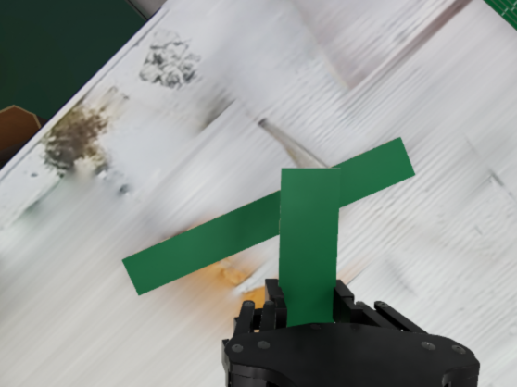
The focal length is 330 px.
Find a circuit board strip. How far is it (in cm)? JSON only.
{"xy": [305, 252], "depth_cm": 17.6}
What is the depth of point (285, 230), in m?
0.175
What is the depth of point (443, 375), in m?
0.107
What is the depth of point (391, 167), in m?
0.245
